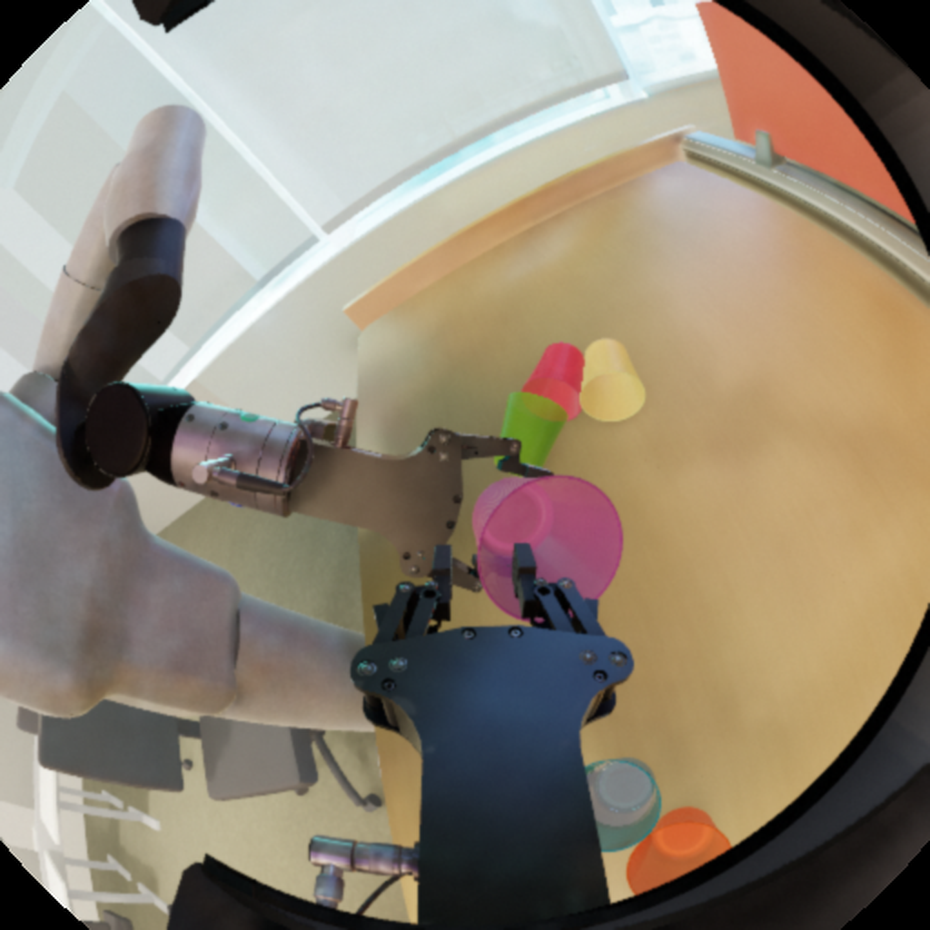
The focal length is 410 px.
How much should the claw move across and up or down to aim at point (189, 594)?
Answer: 29.1 cm to the left, then 15.5 cm down
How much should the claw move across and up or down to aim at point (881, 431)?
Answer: 42.8 cm to the right, then 3.0 cm up
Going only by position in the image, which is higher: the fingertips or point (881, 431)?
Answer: point (881, 431)
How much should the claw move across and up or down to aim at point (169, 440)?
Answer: 17.6 cm to the left, then 4.6 cm up
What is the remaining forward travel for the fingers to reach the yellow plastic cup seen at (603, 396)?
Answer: around 31.6 cm
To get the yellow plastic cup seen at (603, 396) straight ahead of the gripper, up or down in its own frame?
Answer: down
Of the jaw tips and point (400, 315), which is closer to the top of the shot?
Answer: point (400, 315)
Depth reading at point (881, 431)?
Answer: around 27.0 cm
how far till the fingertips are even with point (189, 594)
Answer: around 11.4 cm
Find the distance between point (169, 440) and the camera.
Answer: around 19.3 cm
